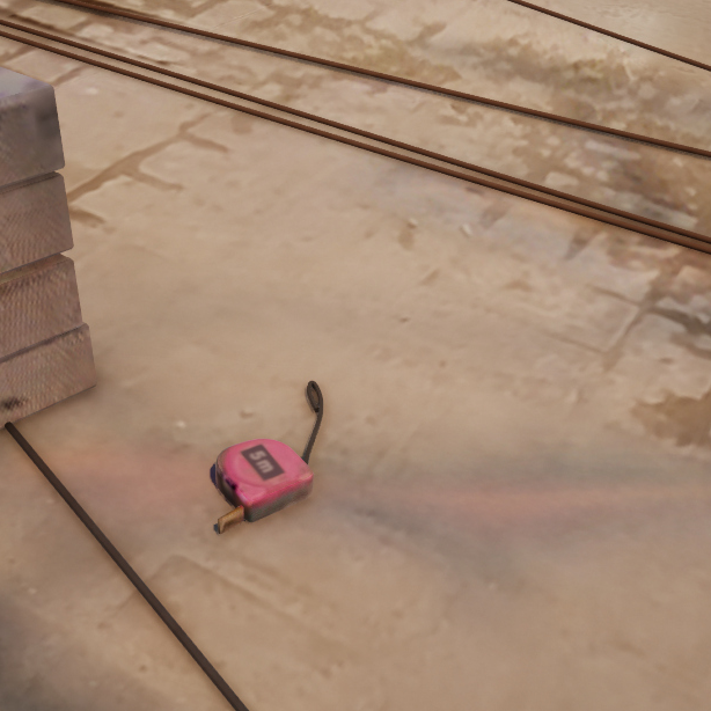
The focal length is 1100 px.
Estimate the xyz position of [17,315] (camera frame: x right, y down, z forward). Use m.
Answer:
(-0.281, -0.033, 0.919)

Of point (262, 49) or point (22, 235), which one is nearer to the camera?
point (22, 235)

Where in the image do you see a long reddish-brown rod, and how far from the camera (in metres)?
(250, 111), 1.448 metres

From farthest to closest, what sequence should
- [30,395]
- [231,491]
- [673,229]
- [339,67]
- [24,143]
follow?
[339,67]
[673,229]
[30,395]
[231,491]
[24,143]

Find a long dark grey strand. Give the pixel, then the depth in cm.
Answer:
[48, 471], 93.2 cm

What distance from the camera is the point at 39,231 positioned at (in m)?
0.899

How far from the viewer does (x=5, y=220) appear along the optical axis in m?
0.872

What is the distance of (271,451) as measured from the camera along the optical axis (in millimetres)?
931

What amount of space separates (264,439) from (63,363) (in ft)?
0.652

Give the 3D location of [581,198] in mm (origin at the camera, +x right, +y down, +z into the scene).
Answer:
(270, -187, 1314)

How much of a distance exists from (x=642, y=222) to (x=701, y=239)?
0.230 feet

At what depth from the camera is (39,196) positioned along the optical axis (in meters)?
0.882

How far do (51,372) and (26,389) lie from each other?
27mm

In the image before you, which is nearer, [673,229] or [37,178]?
[37,178]

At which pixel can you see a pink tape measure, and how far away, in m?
(279, 484), 0.903 m

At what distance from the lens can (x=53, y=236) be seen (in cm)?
91.0

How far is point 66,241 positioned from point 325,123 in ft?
1.941

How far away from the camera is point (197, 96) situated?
147.8 cm

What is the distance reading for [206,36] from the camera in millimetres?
1620

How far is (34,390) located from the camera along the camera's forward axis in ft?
3.212
